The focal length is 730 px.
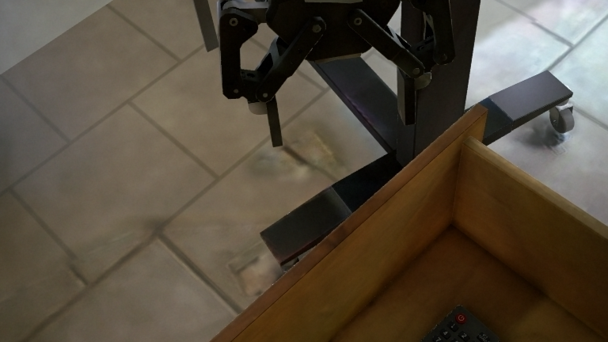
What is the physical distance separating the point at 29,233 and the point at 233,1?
3.727 feet

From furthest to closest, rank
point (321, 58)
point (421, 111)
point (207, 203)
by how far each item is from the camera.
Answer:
point (207, 203) → point (421, 111) → point (321, 58)

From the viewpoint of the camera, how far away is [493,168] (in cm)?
57.4

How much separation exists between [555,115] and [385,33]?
108.7cm

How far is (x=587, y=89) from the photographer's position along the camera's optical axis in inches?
60.64

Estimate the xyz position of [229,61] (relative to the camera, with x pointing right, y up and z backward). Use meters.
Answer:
(-0.046, 0.068, -0.455)

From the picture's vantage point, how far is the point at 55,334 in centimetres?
132.0

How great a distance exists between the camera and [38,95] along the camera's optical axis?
1.654 m

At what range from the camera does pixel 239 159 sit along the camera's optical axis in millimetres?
1508

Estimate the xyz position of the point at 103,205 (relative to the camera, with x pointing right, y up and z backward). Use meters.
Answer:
(-0.401, -0.069, -1.470)

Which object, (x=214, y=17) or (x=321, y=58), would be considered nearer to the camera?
(x=321, y=58)

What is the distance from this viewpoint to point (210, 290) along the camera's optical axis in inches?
52.97

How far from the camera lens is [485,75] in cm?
158.3

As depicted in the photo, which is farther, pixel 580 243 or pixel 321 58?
pixel 580 243

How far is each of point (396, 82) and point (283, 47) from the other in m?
1.137

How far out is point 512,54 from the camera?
1611 mm

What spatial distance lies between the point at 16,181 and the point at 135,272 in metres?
0.357

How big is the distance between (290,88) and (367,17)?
116.4 cm

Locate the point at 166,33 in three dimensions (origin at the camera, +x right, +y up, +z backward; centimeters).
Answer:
(-32.4, 32.4, -173.3)

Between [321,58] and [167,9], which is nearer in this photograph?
[321,58]

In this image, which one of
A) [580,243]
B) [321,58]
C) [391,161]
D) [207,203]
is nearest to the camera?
[321,58]

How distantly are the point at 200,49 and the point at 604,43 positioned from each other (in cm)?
90.0

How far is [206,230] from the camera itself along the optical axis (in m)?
1.418
